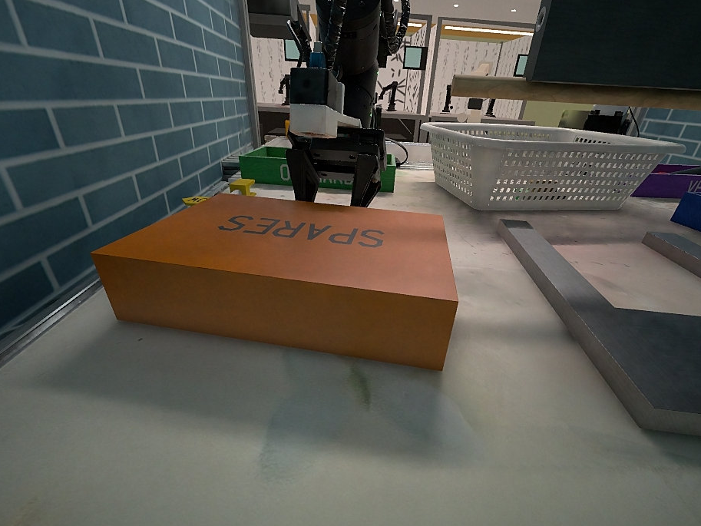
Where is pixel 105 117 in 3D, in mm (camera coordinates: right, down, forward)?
(-275, -164, 358)

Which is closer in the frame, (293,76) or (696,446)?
(696,446)

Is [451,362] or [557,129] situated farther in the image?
[557,129]

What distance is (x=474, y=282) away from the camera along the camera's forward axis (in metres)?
0.277

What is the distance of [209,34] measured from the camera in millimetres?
617

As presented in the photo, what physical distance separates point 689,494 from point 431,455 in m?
0.111

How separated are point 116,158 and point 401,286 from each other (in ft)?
1.296

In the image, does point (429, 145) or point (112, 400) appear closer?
point (112, 400)

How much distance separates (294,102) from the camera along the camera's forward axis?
0.234 m

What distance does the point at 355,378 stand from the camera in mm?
181

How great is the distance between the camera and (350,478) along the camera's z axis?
13.4 centimetres

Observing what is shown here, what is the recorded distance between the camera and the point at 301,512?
0.123 meters

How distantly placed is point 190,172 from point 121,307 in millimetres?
420

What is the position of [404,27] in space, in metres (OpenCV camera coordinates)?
(0.062, -0.268, 0.340)

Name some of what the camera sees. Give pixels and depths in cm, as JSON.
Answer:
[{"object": "orange box", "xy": [299, 247], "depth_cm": 21.1}, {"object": "white plastic basket", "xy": [478, 178], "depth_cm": 43.4}, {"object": "blue crate", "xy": [696, 208], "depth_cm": 41.4}]

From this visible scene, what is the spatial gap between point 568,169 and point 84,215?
1.994ft

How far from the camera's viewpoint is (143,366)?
0.187 metres

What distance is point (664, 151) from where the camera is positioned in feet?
1.326
